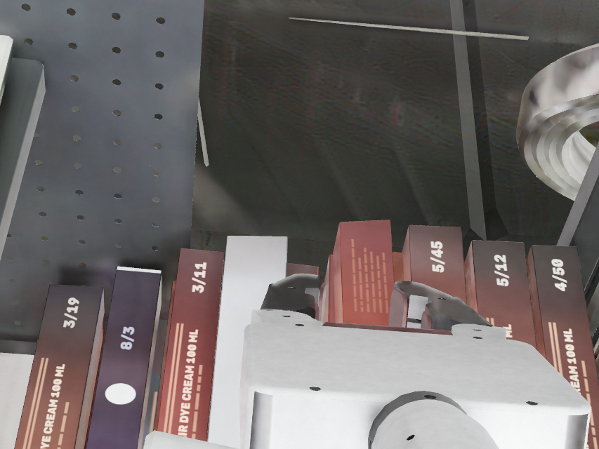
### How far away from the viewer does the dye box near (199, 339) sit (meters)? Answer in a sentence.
The dye box near (199, 339) is at a depth of 0.882 m.

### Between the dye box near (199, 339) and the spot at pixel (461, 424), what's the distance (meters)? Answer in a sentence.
The actual distance between the dye box near (199, 339) and the spot at pixel (461, 424) is close to 0.438 m.

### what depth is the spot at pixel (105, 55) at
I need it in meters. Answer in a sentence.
The camera is separated from the spot at pixel (105, 55) by 0.823 m.

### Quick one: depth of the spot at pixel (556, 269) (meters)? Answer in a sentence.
Measured from the camera, the spot at pixel (556, 269) is 0.892 m away.

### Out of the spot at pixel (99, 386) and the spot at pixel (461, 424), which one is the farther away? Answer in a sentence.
Depth comparison of the spot at pixel (99, 386) and the spot at pixel (461, 424): the farther is the spot at pixel (99, 386).

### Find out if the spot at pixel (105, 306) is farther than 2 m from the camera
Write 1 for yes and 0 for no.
0

